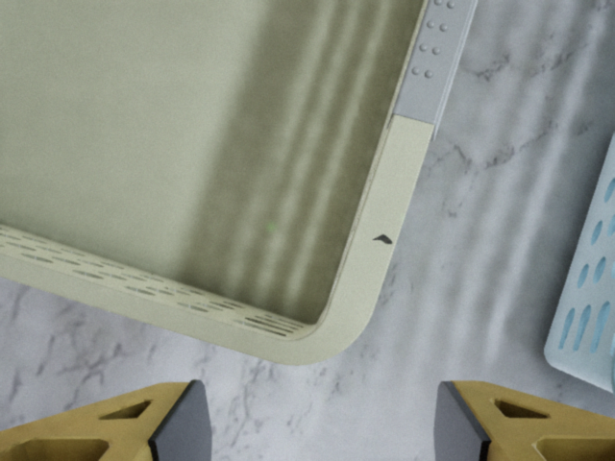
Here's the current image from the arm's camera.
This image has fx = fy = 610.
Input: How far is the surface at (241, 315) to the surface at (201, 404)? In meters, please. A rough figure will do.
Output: 0.09 meters
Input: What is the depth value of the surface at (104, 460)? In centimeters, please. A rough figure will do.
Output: 7 centimeters
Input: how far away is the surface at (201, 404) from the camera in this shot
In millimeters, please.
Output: 90 millimeters
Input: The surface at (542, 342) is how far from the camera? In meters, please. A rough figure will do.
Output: 0.22 meters
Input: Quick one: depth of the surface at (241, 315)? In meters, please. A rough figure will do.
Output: 0.18 meters
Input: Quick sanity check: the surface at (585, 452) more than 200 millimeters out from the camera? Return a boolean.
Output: False
